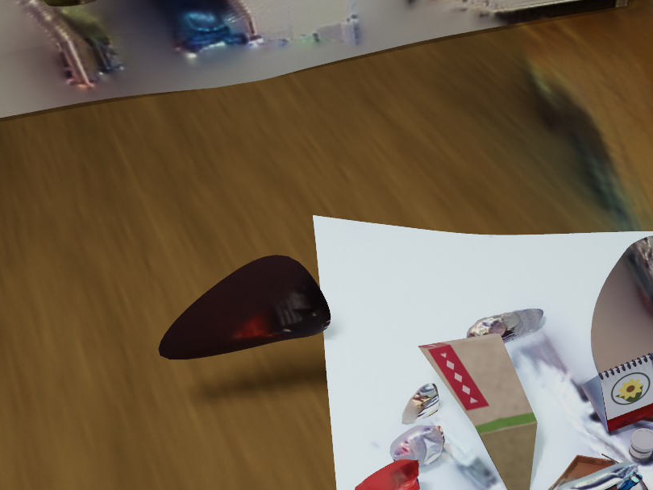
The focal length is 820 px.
1. Calculate the distance from the point at (x=246, y=294) to the brown package at (x=505, y=427). Use cm.
63
2. Can you estimate how far the red packet at (x=401, y=484) is from the point at (x=270, y=278) in cm?
51
3. Between the point at (x=460, y=362) and the point at (x=445, y=379), what's the distance in cm?
5
4. Find the distance between the brown package at (x=505, y=427) and the camera. Use cm.
169
5. Can you tell how far the point at (x=173, y=355) is from the camera in cm?
203
6. Estimate the distance from the camera to the red packet at (x=401, y=484). Use cm.
162
